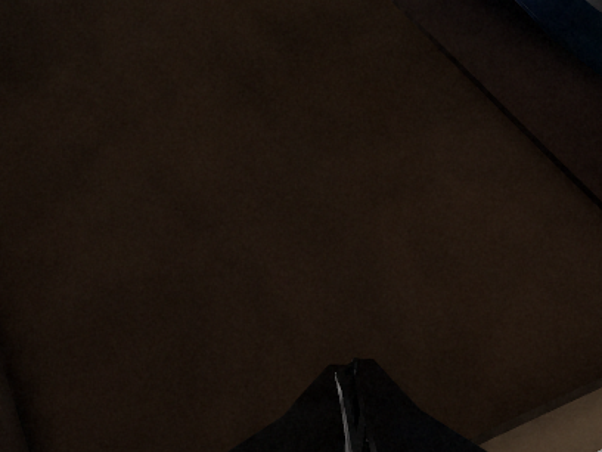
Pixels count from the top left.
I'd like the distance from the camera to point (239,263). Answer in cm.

It's 23.0 cm away.

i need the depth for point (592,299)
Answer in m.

0.206 m.

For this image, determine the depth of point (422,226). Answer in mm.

Close to 229 mm.

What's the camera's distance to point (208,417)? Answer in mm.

Depth: 202 mm.

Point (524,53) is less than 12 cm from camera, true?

no

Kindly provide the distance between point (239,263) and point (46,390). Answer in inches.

roughly 2.1 in

